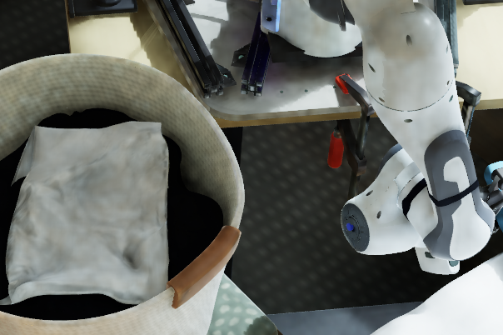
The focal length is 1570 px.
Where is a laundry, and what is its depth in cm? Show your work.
Location: (108, 182)
Edges: (13, 213), (167, 213)
Size in pixels = 167 - 13 = 154 px
Actual size ≈ 19.3 cm
Distance from the camera = focal length * actual size / size in pixels = 1570 * 19.3 / 154 = 196.8 cm
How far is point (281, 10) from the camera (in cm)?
233.0
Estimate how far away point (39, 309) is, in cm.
193.1
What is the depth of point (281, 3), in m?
2.323
